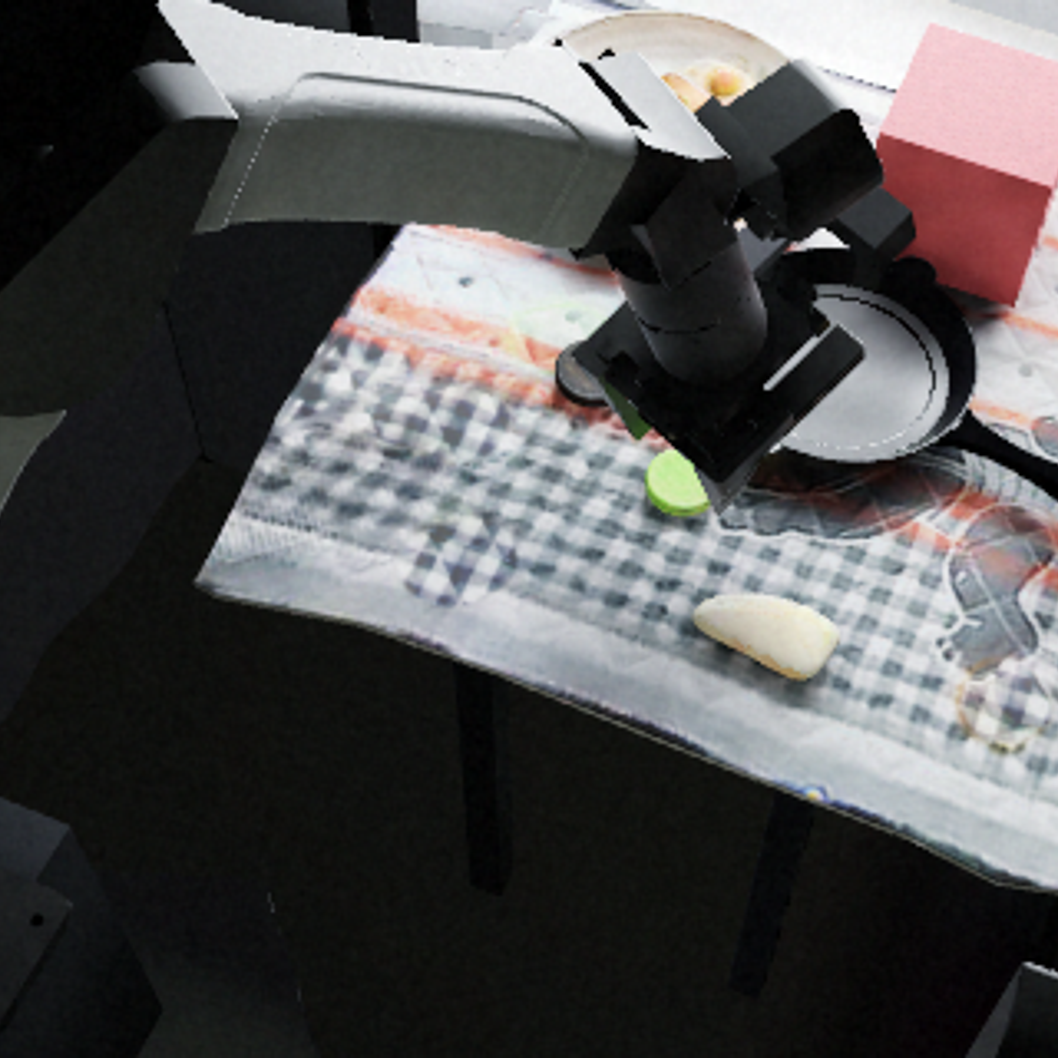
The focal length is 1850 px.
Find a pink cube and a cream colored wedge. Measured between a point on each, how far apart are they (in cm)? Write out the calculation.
Pink cube: pixel (973, 143), depth ≈ 100.8 cm
Cream colored wedge: pixel (758, 623), depth ≈ 92.7 cm
Offset across the image ≈ 28.4 cm
Depth offset = 100.8 - 92.7 = 8.1 cm
Total distance = sqrt(offset across the image^2 + depth offset^2) = sqrt(28.4^2 + 8.1^2) = 29.5 cm
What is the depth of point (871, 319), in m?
1.056
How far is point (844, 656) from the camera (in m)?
0.938
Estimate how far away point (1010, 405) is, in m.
1.036
